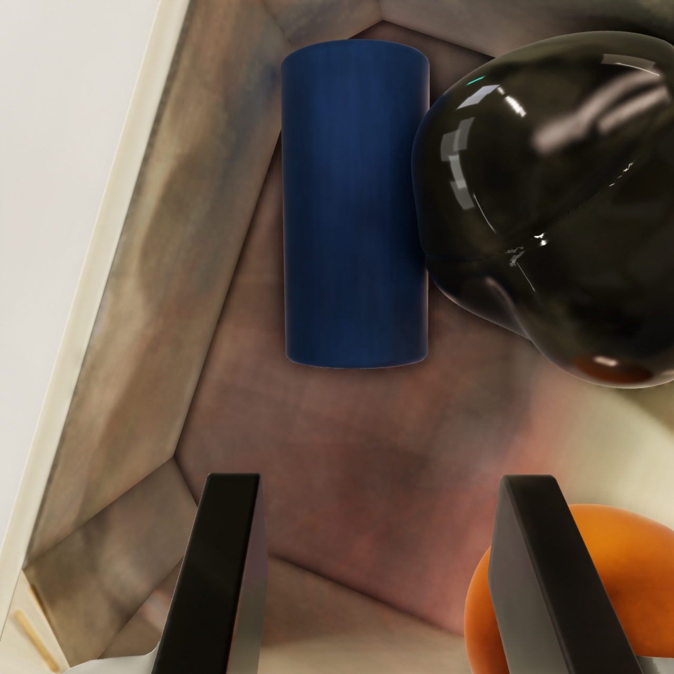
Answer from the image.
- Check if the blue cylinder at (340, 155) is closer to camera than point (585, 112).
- nope
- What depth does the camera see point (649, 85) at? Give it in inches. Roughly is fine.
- 3 in
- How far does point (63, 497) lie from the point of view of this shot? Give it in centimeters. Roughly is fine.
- 10 cm
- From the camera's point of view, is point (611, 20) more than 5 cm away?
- yep
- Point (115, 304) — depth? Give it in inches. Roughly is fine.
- 4 in
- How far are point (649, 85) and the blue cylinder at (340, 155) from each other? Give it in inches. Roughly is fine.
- 2 in
